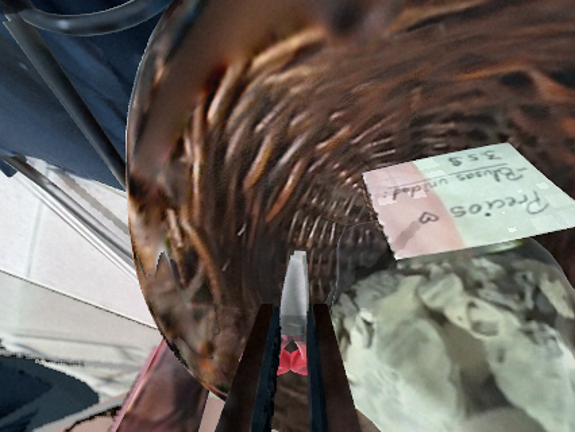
Operator: Estimate the left/right move needed to align the gripper with pixel (x=504, y=155). Roughly is fine. Spell it out.
Robot: fourteen centimetres right
Operator: To line the hand up with pixel (x=196, y=178), how far left or right, and how far up or down? Roughly is fine. Spell it out.
Robot: six centimetres left, six centimetres up
Operator: Determine the lateral and vertical displacement of the end effector required to align it with pixel (x=205, y=54) in the gripper frame. Roughly is fine. Spell it out.
Robot: four centimetres left, twelve centimetres up
Operator: How much does the wrist need to advance for the fingertips to be even with pixel (x=196, y=178)? Roughly is fine. Spell it out.
Robot: six centimetres
Operator: How far should the end effector advance along its axis to be level with pixel (x=205, y=54)? Roughly is fine. Spell it out.
Robot: two centimetres
